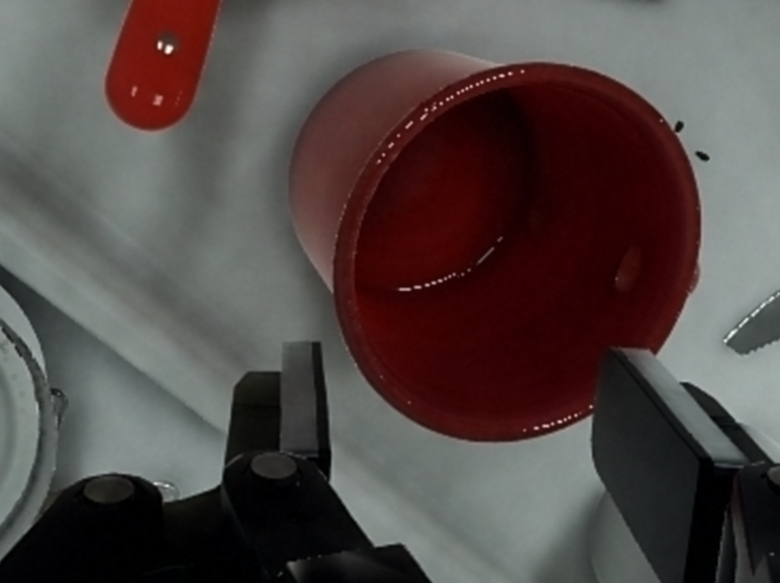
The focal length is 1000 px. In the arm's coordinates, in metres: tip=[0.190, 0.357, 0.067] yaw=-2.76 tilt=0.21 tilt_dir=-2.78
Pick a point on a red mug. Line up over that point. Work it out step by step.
Red mug: pixel (552, 233)
Going straight down, the gripper lands at: (352, 270)
Gap right in the picture ≈ 0.078 m
Gap up in the picture ≈ -0.013 m, ignoring height (the point only appears above the landing spot because of the viewpoint)
Picture right, in the arm's axes = (cos(yaw), sin(yaw)) = (cos(-2.76), sin(-2.76)) = (-0.928, -0.372)
Picture up, in the arm's axes = (-sin(yaw), cos(yaw)) = (0.372, -0.928)
Move = gap right × picture right + gap up × picture up = 0.078 × (-0.928, -0.372) + (-0.013) × (0.372, -0.928) = (-0.077, -0.017) m
Target = tip + move = (0.190, 0.357) + (-0.077, -0.017) = (0.113, 0.340) m
Length of the move = √((-0.077)² + (-0.017)²) = 0.079 m
Lined up before moving (within 0.02 m)? 0.079 ≥ 0.02, so no
